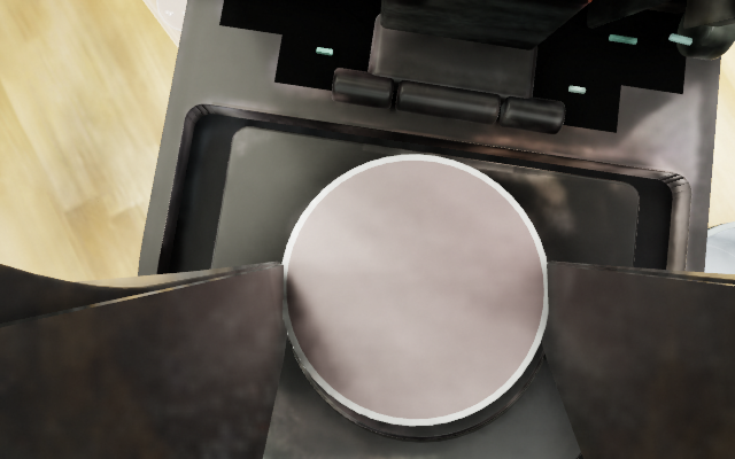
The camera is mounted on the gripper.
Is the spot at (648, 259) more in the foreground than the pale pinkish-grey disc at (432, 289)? No.
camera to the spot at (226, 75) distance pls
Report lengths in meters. 0.119 meters from the camera.
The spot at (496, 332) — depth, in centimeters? Depth: 10.0 centimeters.
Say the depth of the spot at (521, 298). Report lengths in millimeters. 101 millimeters or so.
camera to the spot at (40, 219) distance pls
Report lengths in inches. Roughly 15.2 inches.
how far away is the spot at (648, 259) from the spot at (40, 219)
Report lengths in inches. approx 15.5 inches
